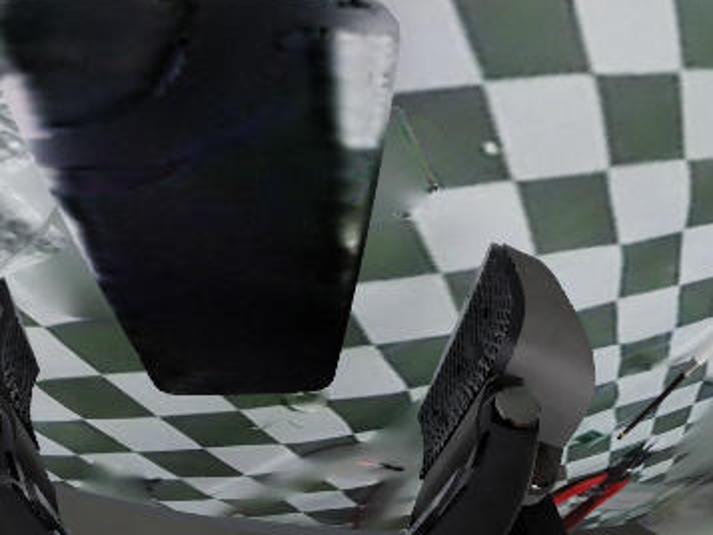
- Range to the black phone at (162, 102)? Answer in a sentence.
- The camera sees the black phone at (162, 102) at a depth of 106 millimetres.
- how far the black phone at (162, 102) from the red handled pliers at (592, 490)
Answer in a sentence.
- The direct distance between the black phone at (162, 102) and the red handled pliers at (592, 490) works out to 375 millimetres.
- What is the depth value of the red handled pliers at (592, 490)? Answer in a sentence.
- The red handled pliers at (592, 490) sit 343 millimetres from the camera.
- Camera-to-spot at (126, 140) range? Answer in a sentence.
- The image puts the spot at (126, 140) at a depth of 110 millimetres.
- distance from camera to the spot at (326, 44)? Answer in a sentence.
- The estimated depth of the spot at (326, 44) from the camera is 105 millimetres.
- From the camera, how far is the spot at (520, 286)? Use a full sentence.
- The distance between the camera and the spot at (520, 286) comes out to 94 millimetres.
- How far is the spot at (126, 140) away from the spot at (536, 388)? Answer in a sentence.
- The spot at (536, 388) lies at a distance from the spot at (126, 140) of about 99 millimetres.
- Tell me the distance from the camera to the spot at (536, 388). Answer in a sentence.
- The distance from the camera to the spot at (536, 388) is 88 millimetres.
